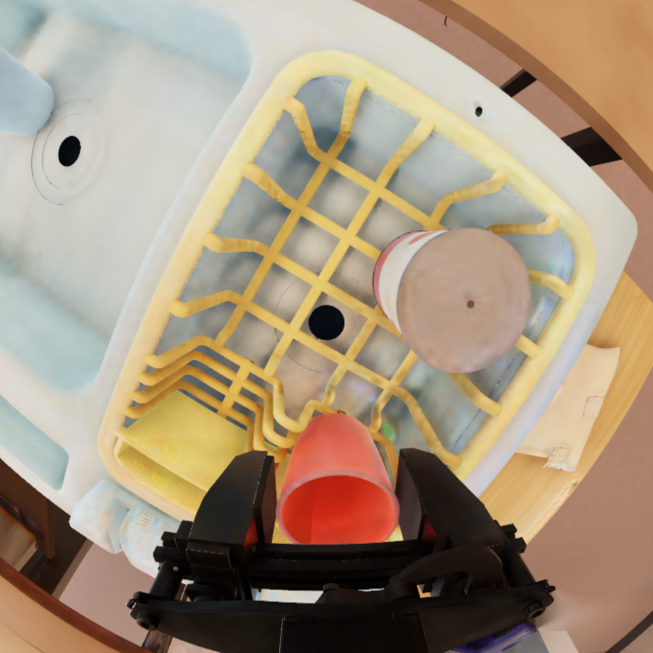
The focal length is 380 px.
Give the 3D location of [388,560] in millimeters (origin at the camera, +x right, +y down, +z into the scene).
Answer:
(16, 61, 84)

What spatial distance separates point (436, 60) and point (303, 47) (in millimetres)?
46

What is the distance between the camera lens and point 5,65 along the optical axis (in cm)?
9.9

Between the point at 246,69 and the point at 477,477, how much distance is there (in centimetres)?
20.1

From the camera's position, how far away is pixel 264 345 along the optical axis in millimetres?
180

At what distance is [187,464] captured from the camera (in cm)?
13.5

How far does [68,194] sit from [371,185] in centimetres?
16.5

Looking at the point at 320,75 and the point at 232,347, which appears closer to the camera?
the point at 320,75

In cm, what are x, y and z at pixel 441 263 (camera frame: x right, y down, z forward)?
(3.4, -1.8, 10.5)

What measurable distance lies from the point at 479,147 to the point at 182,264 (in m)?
0.103

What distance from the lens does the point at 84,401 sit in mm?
130

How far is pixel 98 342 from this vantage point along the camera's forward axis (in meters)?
0.176

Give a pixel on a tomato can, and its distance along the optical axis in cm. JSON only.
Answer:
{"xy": [422, 288], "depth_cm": 10.6}

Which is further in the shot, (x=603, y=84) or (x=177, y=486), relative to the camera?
(x=603, y=84)

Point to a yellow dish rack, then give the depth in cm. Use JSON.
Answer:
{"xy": [159, 442], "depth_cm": 13.5}

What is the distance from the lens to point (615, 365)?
20.8 cm

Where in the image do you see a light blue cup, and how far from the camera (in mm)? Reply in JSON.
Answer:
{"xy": [4, 93], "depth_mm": 106}

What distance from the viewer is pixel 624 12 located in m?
0.170

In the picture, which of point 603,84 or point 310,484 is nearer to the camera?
point 310,484

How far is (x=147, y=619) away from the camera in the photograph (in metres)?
0.060
